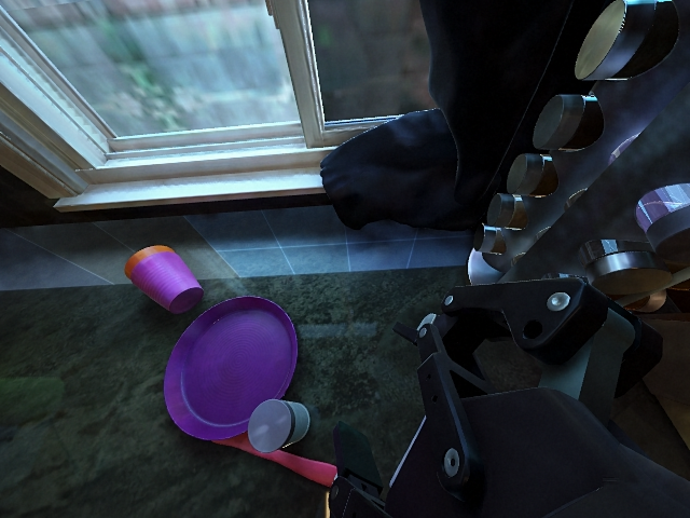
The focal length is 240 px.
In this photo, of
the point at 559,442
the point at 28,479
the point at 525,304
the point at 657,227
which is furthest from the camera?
the point at 28,479

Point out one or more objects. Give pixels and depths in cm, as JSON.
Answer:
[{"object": "purple plate", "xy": [236, 355], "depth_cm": 35.4}, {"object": "spice jar", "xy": [621, 272], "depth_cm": 18.0}]

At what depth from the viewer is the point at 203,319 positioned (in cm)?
37.4

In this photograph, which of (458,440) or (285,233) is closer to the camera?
(458,440)

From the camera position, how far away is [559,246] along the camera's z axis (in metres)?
0.23

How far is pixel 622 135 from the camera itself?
0.19m

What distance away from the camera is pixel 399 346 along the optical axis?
34.6 cm

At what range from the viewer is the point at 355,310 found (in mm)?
381

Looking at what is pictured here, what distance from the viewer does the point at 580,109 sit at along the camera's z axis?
0.19 metres

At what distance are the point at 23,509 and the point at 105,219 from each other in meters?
0.49

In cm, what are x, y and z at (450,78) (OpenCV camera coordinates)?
(12.2, -21.0, 27.8)

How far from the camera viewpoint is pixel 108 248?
0.49 m

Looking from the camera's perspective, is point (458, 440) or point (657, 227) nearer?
point (458, 440)

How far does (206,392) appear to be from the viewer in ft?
1.08

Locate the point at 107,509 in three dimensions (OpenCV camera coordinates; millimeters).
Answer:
(-273, 288, 274)

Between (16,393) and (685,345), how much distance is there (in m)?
0.86

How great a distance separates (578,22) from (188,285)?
1.778 ft

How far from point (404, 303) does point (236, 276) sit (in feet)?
0.98
